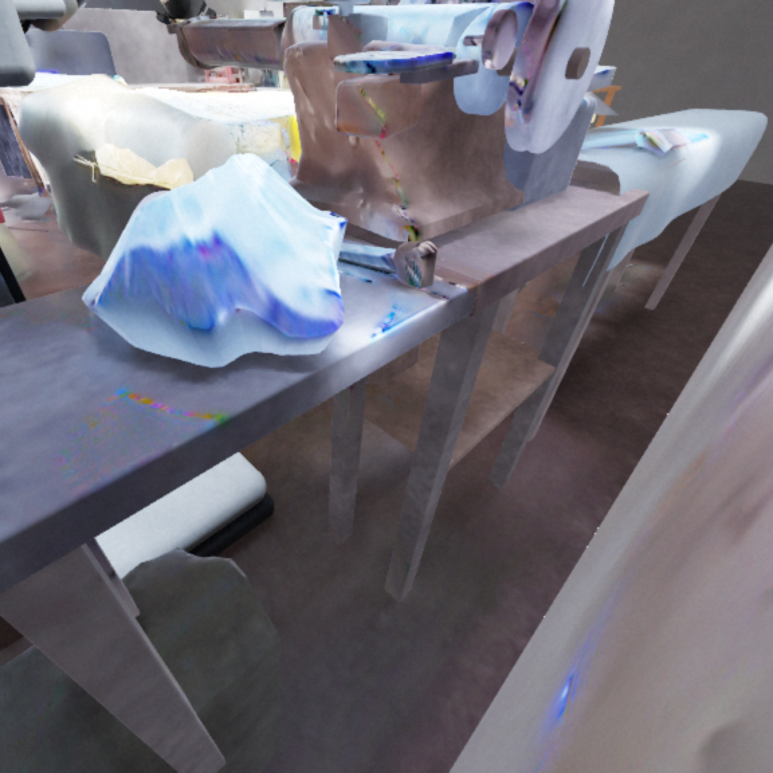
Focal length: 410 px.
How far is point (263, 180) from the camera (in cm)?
32.6
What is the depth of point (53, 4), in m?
0.674
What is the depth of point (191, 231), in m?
0.272
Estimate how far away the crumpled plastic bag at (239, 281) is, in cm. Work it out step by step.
Physical size ≈ 15.8 cm
Edge pixels: (135, 208), (327, 343)
Size in pixels = √((327 - 135)² + (343 - 208)²) = 235 px
Depth = focal length · physical size / size in pixels = 410 · 15.8 / 235 = 27.6 cm
